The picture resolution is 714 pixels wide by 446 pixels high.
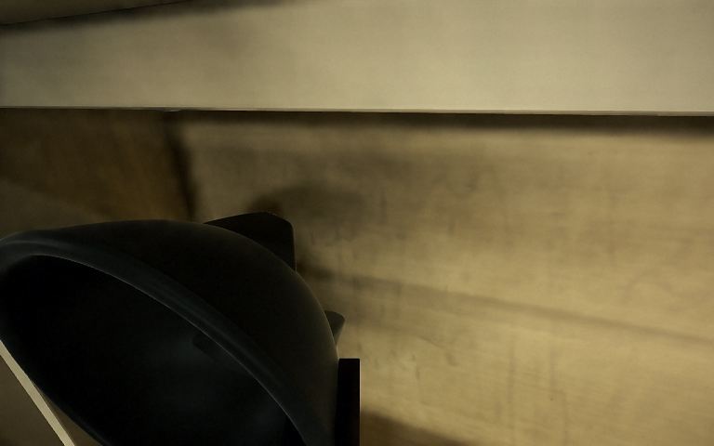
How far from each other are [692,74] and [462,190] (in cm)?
9.7

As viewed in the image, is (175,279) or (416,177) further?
(416,177)

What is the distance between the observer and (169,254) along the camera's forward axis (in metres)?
0.063

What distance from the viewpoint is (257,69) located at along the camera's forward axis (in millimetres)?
34

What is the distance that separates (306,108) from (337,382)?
79 mm

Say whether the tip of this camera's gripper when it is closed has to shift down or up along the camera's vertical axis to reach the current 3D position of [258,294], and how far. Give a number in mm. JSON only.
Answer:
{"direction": "up", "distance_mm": 36}

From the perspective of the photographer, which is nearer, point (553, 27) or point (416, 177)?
point (553, 27)

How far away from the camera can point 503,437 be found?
0.542ft

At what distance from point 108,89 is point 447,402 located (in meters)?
0.205

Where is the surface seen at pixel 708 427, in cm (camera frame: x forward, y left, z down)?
(12.5, -16.0, 9.3)

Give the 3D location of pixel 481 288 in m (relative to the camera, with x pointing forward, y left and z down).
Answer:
(0.133, -0.060, 0.032)

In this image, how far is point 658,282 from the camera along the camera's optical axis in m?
0.109

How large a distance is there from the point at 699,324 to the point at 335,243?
15.7 centimetres

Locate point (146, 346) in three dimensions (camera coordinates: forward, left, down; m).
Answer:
(0.128, 0.098, 0.058)

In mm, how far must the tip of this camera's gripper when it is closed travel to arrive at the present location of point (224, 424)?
73

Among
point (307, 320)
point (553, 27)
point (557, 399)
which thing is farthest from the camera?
point (557, 399)

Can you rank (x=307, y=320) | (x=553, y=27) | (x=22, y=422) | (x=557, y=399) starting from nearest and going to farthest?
(x=553, y=27)
(x=307, y=320)
(x=557, y=399)
(x=22, y=422)

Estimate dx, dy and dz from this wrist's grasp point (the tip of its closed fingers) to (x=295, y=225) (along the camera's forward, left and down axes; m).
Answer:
(0.057, 0.025, -0.052)

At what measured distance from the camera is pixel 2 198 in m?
0.100

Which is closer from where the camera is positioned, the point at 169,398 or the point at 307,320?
the point at 307,320

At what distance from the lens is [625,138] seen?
0.095 metres

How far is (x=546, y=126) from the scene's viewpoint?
0.101 m

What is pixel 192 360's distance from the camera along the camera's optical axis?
13.6 cm

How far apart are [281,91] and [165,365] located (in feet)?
0.503

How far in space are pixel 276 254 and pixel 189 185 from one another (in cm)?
10.6

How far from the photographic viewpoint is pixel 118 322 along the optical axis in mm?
120

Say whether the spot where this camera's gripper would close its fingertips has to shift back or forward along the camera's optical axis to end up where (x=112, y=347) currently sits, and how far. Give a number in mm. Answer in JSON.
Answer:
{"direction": "forward", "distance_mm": 24}
